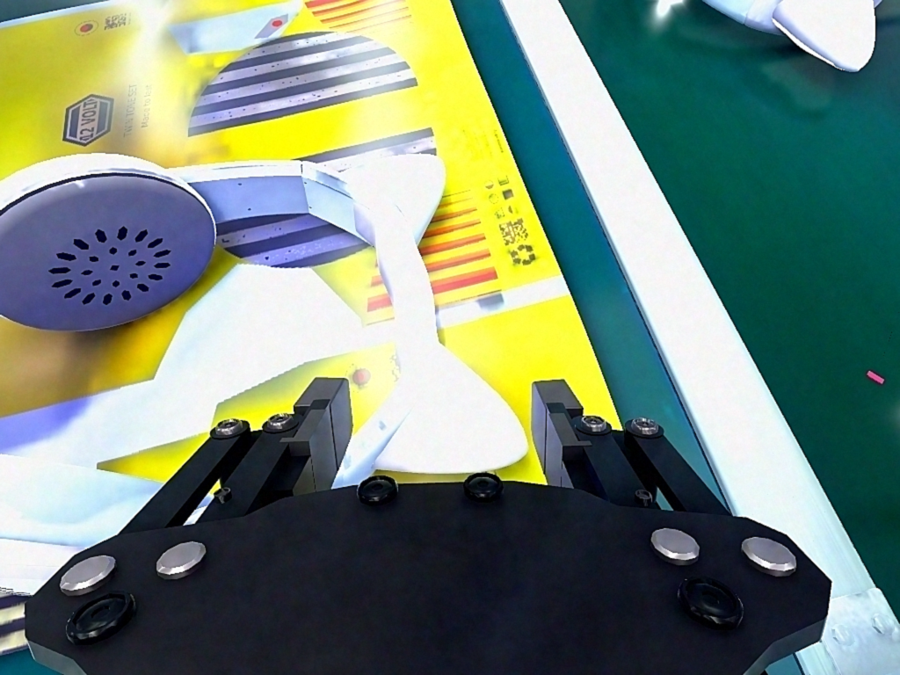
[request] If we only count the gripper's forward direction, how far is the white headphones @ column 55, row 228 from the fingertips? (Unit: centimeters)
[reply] 7.9
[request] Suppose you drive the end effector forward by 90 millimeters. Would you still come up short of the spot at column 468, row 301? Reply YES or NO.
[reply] YES
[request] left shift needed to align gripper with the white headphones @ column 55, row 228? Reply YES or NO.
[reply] YES
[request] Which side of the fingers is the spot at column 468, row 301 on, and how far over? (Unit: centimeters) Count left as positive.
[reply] -1.2
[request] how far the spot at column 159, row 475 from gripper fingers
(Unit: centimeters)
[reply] 16.7
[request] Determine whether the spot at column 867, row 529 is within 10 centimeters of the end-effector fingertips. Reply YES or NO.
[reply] NO
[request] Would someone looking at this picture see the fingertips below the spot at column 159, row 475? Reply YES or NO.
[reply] NO
